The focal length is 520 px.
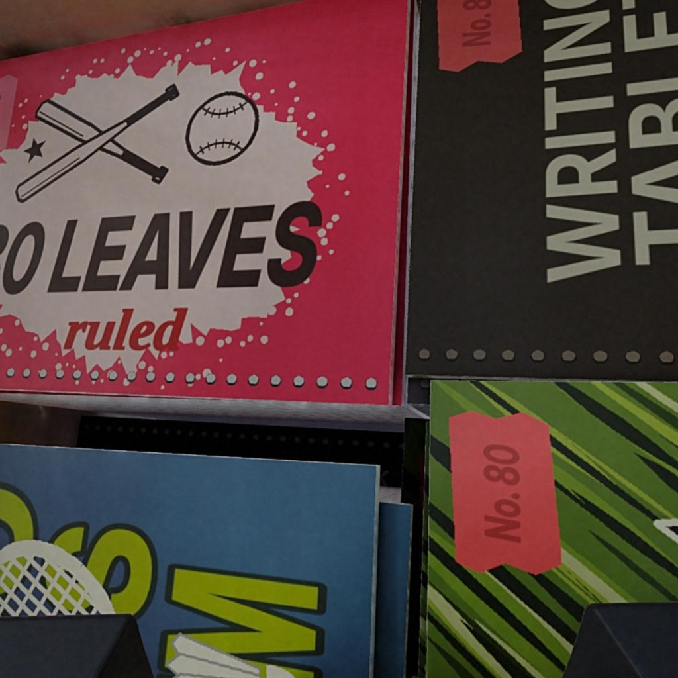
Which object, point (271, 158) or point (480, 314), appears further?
point (271, 158)

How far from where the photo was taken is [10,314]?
0.20m

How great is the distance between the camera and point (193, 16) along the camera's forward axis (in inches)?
8.17

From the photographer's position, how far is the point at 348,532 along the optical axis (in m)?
0.15

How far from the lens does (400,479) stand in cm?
24.2

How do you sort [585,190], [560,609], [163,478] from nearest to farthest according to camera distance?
1. [560,609]
2. [585,190]
3. [163,478]

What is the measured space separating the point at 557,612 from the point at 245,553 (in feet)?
0.28

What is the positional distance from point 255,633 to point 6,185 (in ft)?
0.64

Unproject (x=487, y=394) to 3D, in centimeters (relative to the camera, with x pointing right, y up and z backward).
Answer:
(4.0, -1.5, -13.9)

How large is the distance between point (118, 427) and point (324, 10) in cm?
23.0

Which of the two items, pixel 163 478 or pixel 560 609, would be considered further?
pixel 163 478

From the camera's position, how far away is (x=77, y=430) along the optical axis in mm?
300

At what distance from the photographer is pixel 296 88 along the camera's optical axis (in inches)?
7.20

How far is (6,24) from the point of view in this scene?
8.56 inches

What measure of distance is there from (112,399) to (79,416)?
0.12 meters

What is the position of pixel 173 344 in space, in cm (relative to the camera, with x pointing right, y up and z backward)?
(-5.5, -0.2, -17.4)

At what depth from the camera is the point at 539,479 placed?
0.430 ft
